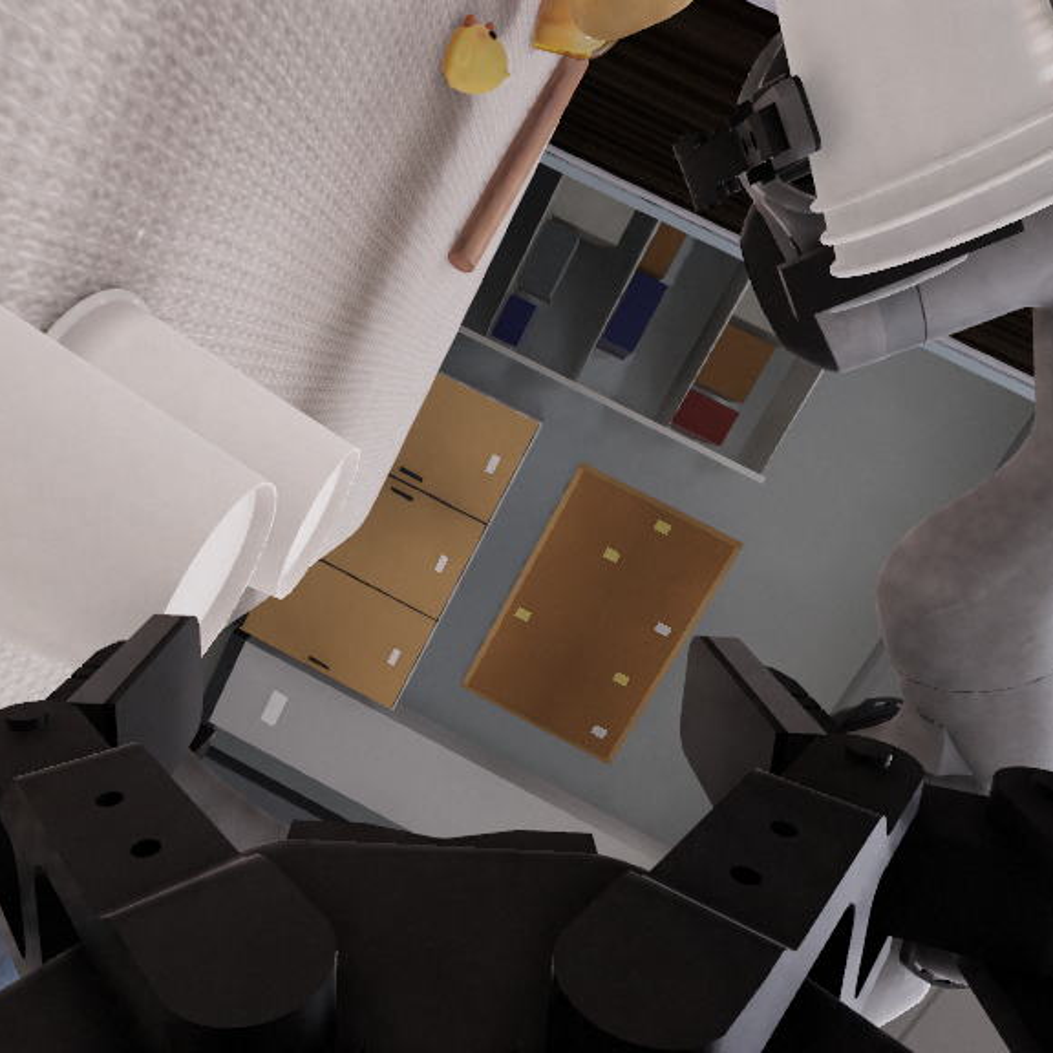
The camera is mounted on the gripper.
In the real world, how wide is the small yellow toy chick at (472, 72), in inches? 1.3 inches
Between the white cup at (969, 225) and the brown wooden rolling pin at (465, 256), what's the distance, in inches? 19.8 inches
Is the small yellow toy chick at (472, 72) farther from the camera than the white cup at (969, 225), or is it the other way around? the small yellow toy chick
